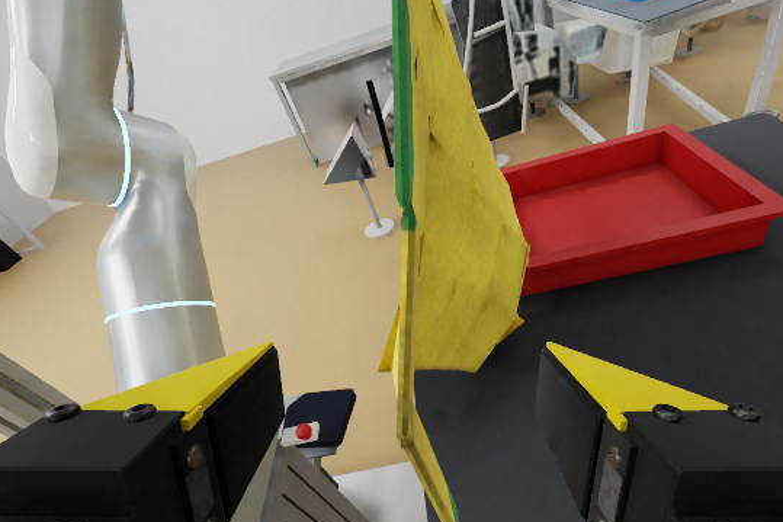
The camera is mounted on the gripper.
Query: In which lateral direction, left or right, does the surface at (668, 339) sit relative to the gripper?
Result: right
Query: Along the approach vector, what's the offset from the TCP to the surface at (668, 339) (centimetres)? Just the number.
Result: 32.1
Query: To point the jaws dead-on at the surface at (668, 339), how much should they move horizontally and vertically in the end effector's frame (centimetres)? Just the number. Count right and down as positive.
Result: [28.1, 12.0]
